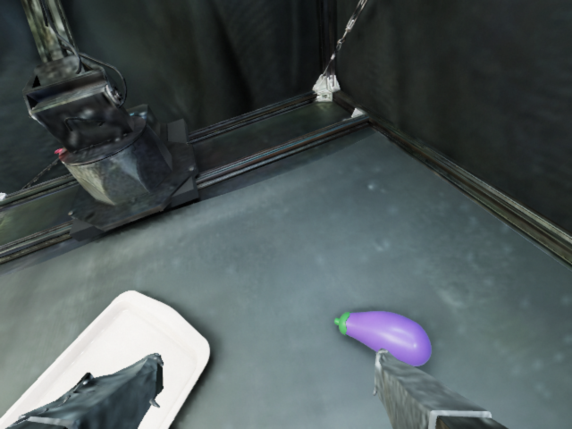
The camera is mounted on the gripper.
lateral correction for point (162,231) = left
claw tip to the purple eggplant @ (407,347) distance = 146 millimetres
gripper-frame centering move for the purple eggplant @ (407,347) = 97 millimetres right, then 73 millimetres down
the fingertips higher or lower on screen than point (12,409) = higher
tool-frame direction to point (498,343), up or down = down
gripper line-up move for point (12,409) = 248 millimetres left, then 161 millimetres down
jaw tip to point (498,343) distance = 226 millimetres
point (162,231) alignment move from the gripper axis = 182 millimetres left, then 47 millimetres down
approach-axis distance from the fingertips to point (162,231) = 273 millimetres
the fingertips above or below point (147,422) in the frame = above
